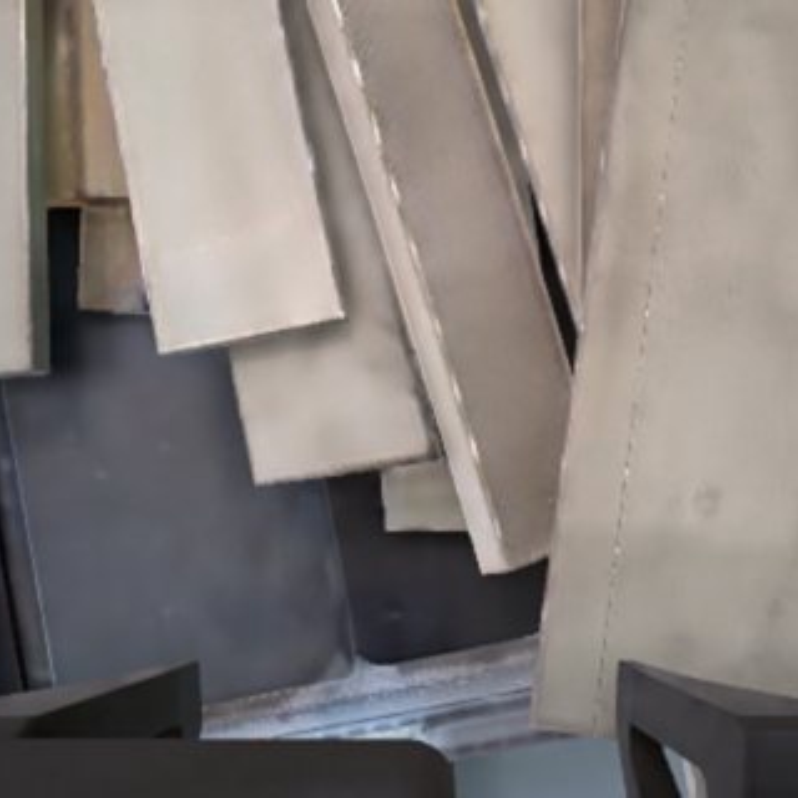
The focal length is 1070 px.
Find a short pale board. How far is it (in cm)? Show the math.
Position in the image: (265, 235)
Edges: (124, 180), (311, 144)
Apparent size = sqrt((311 - 124)^2 + (180 - 144)^2) = 190 px
Physical size ≈ 6.3 cm
Distance = focal length * physical size / apparent size = 1070 * 6.3 / 190 = 35.5 cm
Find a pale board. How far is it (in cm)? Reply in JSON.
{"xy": [298, 382], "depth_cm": 36.3}
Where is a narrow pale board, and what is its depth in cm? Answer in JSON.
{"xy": [412, 183], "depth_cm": 35.6}
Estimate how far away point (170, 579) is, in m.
0.41
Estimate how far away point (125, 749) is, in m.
0.12
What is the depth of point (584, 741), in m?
1.16
